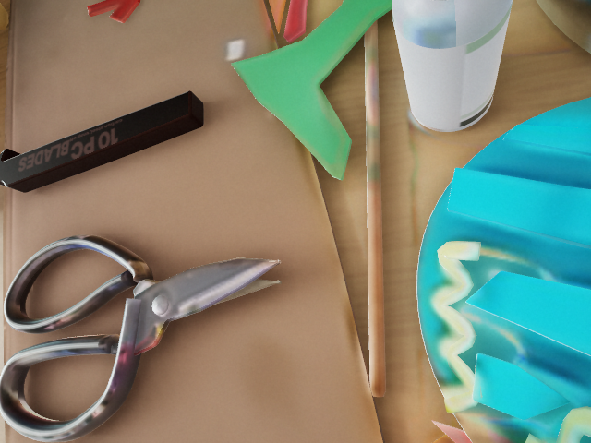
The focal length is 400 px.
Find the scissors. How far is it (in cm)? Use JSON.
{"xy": [152, 301], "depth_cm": 17.5}
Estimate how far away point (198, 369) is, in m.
0.17
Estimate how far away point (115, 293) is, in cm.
18.7
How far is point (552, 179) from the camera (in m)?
0.14
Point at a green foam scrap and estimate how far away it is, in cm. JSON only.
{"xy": [307, 61], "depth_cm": 19.0}
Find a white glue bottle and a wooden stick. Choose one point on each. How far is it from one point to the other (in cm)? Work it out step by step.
White glue bottle: at (449, 47), depth: about 11.4 cm
Wooden stick: at (373, 195), depth: about 16.5 cm
Offset in the image plane: about 4.0 cm
Depth offset = 16.5 - 11.4 = 5.1 cm
Straight-line distance = sqrt(offset in the image plane^2 + depth offset^2) = sqrt(4.0^2 + 5.1^2) = 6.5 cm
